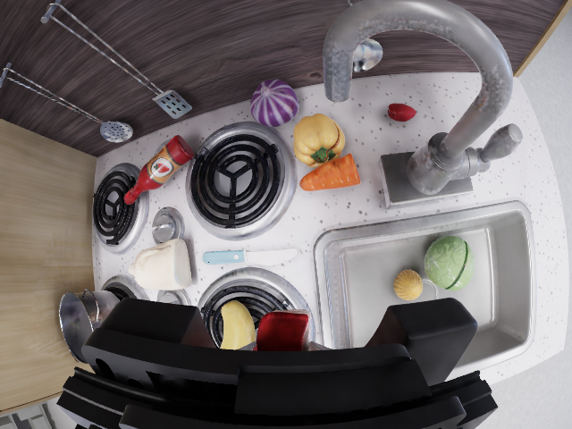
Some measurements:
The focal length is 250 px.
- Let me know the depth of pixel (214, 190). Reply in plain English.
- About 26.0cm from the camera.
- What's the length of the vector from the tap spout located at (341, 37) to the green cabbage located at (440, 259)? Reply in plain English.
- 23.3cm
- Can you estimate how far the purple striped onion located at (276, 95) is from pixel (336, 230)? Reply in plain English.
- Close to 14.6cm.
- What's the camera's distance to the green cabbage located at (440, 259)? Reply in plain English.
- The camera is 22.9cm from the green cabbage located at (440, 259).
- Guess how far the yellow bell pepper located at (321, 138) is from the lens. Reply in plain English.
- 21.2cm.
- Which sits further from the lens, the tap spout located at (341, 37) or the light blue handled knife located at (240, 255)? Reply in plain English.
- I'd go with the light blue handled knife.
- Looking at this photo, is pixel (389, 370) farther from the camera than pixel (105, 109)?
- no
